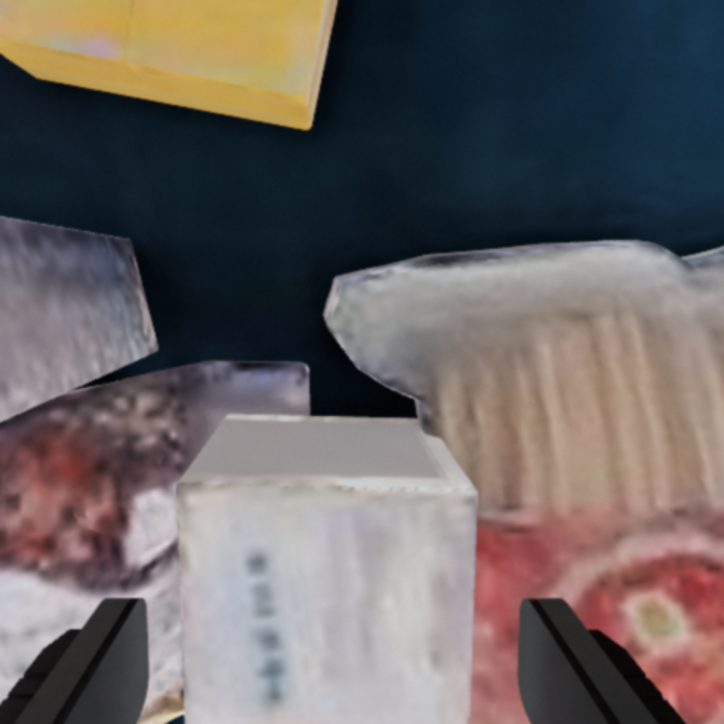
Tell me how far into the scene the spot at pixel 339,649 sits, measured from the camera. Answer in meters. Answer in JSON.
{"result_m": 0.098}
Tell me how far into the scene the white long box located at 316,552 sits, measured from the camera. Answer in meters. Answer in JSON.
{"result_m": 0.095}
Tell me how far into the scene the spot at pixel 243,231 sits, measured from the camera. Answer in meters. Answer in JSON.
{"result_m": 0.128}
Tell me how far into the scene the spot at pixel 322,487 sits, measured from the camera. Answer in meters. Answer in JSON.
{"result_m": 0.093}
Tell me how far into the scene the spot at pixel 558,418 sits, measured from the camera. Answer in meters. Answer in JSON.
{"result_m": 0.118}
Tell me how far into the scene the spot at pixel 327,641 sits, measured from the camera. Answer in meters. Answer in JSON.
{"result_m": 0.098}
